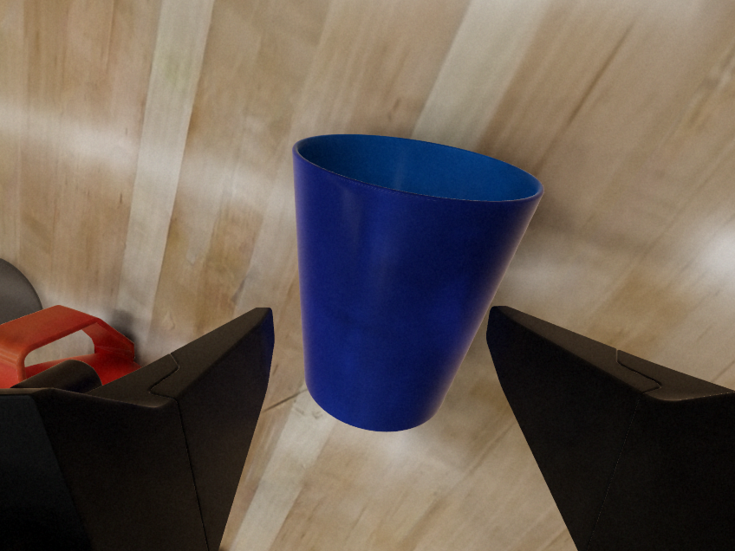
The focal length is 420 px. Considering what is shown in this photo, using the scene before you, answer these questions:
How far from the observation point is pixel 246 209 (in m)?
0.215

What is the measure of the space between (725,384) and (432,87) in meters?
0.169

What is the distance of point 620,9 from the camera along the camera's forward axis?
0.148m

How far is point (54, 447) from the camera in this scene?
0.037 metres

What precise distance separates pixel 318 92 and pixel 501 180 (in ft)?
0.289

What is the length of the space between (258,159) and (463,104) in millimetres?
98

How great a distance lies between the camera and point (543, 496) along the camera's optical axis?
21.3 centimetres

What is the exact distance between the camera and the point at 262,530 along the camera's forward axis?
0.289m

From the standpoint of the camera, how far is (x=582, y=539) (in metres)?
0.075

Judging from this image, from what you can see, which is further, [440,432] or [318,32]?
[440,432]

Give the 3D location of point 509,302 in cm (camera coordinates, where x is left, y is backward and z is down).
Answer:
(-6.3, -18.9, 1.3)

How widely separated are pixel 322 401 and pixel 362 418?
0.018 meters

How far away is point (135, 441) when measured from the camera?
1.92 inches

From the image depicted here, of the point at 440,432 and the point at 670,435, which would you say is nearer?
the point at 670,435

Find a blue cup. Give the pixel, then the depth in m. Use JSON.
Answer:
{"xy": [437, 269], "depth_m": 0.117}

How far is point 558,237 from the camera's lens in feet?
0.574

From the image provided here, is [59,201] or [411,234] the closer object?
[411,234]

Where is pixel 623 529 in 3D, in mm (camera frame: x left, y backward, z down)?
(-40, -65, 40)
